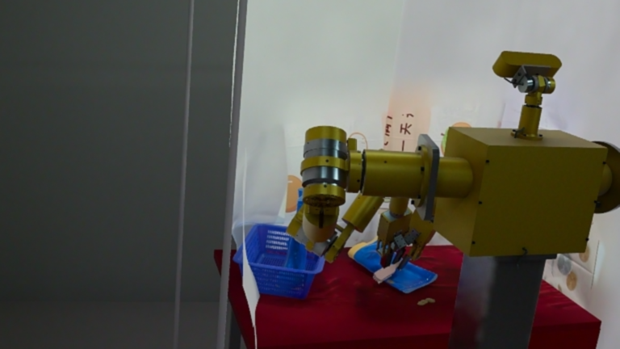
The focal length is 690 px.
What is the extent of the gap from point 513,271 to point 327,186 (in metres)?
0.482

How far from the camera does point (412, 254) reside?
2181 millimetres

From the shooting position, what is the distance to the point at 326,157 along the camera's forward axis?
4.770 feet

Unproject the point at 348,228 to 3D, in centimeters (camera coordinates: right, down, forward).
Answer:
(9.9, 13.8, 176.4)

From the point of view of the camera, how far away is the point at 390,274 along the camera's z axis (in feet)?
7.207

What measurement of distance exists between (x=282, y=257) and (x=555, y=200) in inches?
41.33

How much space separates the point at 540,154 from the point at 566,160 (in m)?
0.070

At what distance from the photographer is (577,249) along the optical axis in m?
1.573

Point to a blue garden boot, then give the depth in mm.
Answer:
(408, 282), 2207 mm

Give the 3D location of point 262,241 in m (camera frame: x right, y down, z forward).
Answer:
(-0.160, 0.228, 2.323)

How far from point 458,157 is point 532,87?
0.228m

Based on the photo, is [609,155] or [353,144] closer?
[353,144]

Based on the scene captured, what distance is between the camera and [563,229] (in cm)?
154.4

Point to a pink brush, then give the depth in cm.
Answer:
(388, 270), 220.7 cm

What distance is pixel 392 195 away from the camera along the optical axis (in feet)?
4.873

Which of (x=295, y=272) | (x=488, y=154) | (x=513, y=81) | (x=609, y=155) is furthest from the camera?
(x=295, y=272)

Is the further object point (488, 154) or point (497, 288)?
point (497, 288)

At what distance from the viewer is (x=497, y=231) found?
149.0 cm

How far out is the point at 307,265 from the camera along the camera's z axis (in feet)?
7.495
